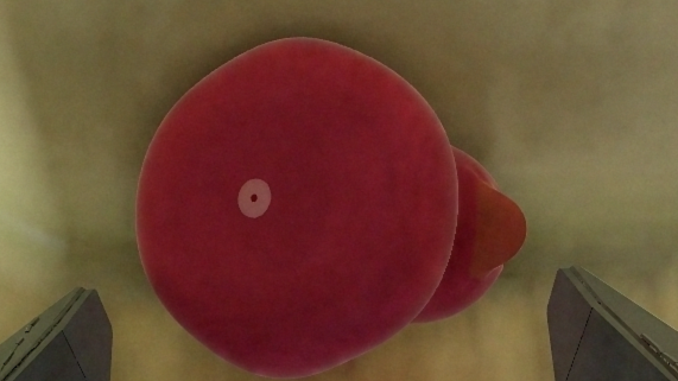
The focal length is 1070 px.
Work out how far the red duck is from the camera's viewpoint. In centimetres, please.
13.1 cm

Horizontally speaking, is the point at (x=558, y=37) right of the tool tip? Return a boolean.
true

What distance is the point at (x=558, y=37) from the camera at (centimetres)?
15.2 cm

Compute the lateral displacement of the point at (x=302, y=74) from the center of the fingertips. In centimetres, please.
left: 0.2 cm

